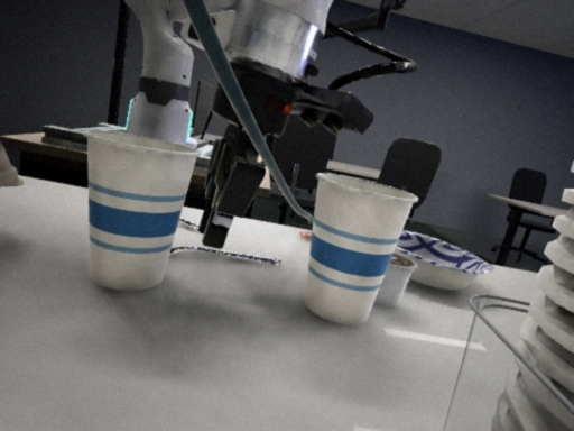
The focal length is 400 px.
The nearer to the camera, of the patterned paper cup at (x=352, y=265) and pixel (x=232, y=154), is the patterned paper cup at (x=352, y=265).
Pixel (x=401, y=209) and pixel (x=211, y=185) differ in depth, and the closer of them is pixel (x=401, y=209).
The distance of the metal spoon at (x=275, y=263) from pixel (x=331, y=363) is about 0.18 meters.
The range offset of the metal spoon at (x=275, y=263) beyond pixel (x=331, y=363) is 0.16 meters.
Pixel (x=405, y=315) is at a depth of 0.38 meters.
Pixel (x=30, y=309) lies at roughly 0.26 meters from the camera.
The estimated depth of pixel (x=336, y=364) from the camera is 0.27 meters.
